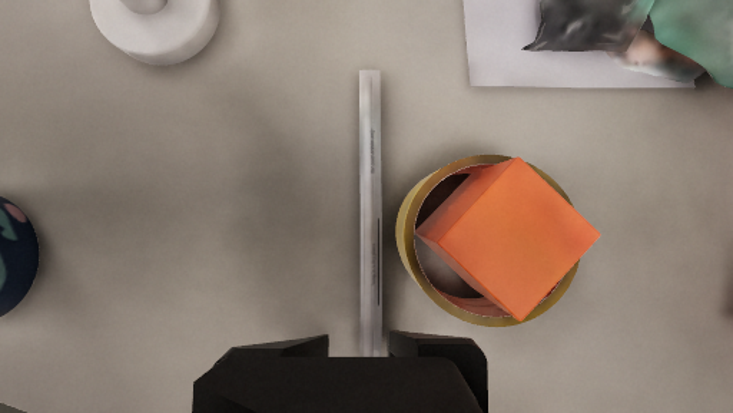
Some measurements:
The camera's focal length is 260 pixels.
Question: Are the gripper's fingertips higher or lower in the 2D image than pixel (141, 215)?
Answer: lower

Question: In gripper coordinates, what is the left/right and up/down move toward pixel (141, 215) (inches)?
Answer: left: 5.3 in / up: 2.9 in

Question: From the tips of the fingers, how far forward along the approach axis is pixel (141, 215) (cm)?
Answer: 0.8 cm

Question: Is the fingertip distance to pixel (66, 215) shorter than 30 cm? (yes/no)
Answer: yes

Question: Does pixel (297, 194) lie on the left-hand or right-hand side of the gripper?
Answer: left

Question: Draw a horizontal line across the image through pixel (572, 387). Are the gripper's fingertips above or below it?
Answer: above

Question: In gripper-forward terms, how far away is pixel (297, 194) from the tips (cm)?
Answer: 0.8 cm

